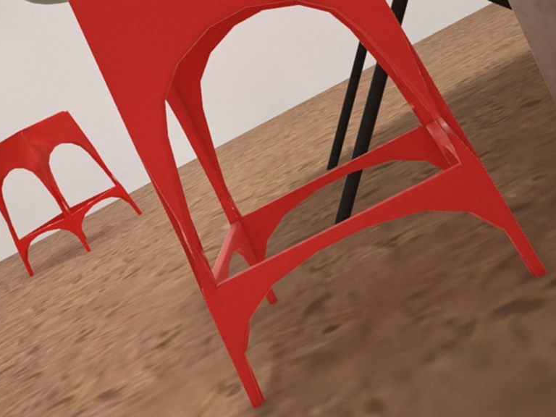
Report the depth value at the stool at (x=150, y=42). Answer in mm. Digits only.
786
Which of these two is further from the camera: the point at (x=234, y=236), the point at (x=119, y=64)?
point at (x=234, y=236)
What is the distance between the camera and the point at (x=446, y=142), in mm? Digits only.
906
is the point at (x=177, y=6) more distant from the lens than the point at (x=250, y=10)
no
